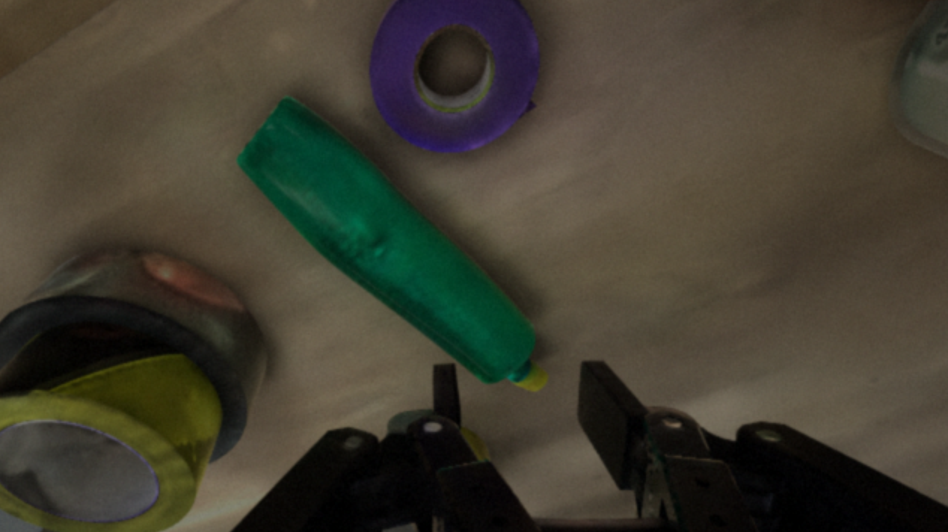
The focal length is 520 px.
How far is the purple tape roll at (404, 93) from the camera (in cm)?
21.7
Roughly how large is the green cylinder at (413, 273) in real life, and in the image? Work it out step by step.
Real size ≈ 20.0 cm
Edges: (261, 125), (523, 379)
Size in pixels = √((523 − 261)² + (379 − 125)²) = 365 px
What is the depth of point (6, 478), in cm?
25.8
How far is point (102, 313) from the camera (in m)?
0.259
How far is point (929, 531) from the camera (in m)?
0.085
